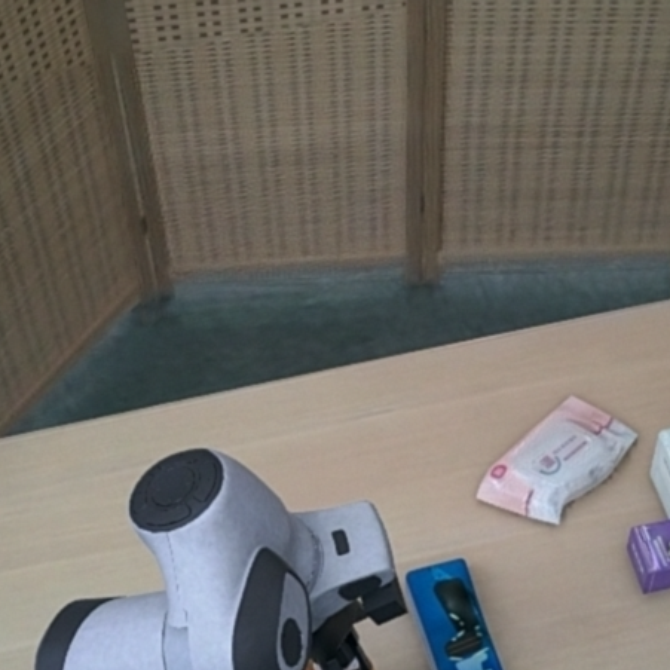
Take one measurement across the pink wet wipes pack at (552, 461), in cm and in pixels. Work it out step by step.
Physical span: about 9.2 cm
Edge pixels: (526, 434), (583, 493)
Span in pixels = sqrt((583 - 526)^2 + (493 - 434)^2) = 82 px
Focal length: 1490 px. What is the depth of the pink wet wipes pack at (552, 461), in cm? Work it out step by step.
Distance = focal length * physical span / span in pixels = 1490 * 9.2 / 82 = 167.2 cm
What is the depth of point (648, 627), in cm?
150.5
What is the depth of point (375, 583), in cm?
107.7
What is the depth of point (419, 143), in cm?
249.9
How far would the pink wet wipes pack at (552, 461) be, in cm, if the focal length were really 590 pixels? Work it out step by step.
Distance = focal length * physical span / span in pixels = 590 * 9.2 / 82 = 66.2 cm
